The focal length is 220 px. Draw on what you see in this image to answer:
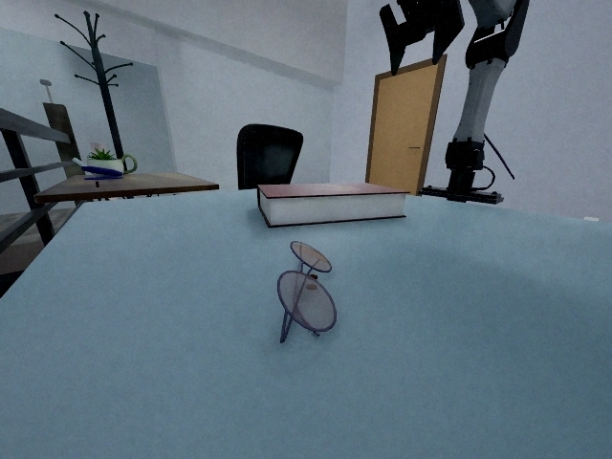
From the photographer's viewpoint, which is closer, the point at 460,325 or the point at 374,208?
the point at 460,325

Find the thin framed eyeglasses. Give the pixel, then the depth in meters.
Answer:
[315, 309], 0.146 meters

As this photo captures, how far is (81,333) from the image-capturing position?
14.2 centimetres

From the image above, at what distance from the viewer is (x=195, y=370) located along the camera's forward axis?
119mm

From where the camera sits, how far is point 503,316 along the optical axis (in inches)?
6.44

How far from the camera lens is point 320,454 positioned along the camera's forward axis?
8.6cm

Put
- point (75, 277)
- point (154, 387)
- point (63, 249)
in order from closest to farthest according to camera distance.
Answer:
point (154, 387), point (75, 277), point (63, 249)

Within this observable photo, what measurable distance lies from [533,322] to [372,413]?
146 mm

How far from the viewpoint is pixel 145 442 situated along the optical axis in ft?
0.29

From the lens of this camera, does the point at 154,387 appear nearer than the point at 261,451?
No

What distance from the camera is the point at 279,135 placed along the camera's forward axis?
126.6 centimetres

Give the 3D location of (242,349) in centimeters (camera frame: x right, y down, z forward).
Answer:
(-3.9, 7.3, 13.2)

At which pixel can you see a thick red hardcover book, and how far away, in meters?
[335,198], 0.381 meters

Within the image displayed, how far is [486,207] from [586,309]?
453mm

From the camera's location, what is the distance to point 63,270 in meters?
0.22

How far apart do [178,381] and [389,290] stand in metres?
0.16

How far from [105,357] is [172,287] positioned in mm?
71

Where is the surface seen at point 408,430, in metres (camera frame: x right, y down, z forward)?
(0.044, 0.087, 0.094)

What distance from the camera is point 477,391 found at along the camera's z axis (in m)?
0.11

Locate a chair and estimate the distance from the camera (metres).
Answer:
(282, 148), 1.346 metres
